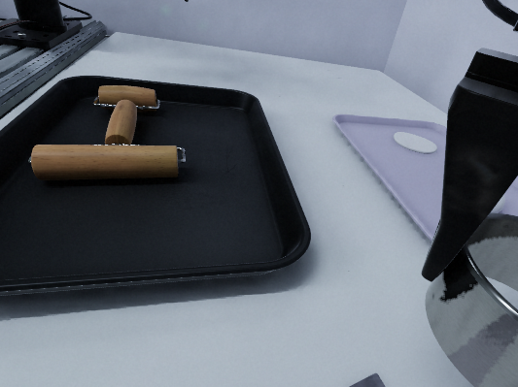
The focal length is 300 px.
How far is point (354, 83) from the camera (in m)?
0.724
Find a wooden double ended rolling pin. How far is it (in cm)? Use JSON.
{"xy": [120, 137], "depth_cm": 28.8}
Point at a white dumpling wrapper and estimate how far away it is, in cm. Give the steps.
Location: (412, 143)
Endpoints: (393, 136), (436, 150)
Apparent size = √((436 − 393)² + (150 − 136)²) = 45 px
True size ≈ 6.5 cm
Depth = focal length × true size ÷ apparent size = 300 × 6.5 ÷ 45 = 43.3 cm
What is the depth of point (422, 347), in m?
0.193
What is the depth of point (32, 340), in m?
0.156
